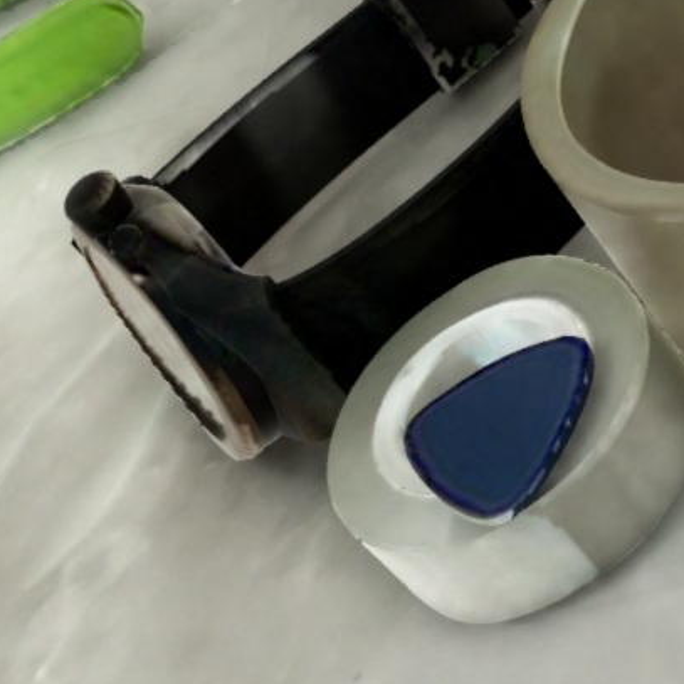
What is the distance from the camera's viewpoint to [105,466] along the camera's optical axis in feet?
1.254

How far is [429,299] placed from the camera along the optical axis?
32.7cm

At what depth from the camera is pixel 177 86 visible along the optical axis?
18.15 inches

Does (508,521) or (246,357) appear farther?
(246,357)

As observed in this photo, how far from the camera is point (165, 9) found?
48.9 cm

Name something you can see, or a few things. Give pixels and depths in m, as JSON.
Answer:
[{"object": "black watch", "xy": [153, 279], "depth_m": 0.325}, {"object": "blue triangular pick", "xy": [464, 439], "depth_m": 0.297}]

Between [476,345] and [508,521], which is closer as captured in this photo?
[508,521]

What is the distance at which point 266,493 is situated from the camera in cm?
35.0

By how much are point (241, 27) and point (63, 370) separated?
0.306 feet

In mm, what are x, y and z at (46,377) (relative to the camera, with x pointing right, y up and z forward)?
(-56, -7, 414)

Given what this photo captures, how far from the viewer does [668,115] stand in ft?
1.028

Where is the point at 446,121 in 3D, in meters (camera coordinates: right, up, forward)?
(0.019, 0.040, 0.391)

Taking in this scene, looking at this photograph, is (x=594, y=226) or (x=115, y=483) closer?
(x=594, y=226)

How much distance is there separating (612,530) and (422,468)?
0.090 feet

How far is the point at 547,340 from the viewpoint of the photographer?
0.310 meters

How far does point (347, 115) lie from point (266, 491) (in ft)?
0.243

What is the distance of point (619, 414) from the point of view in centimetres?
28.6

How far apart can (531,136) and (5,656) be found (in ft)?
0.453
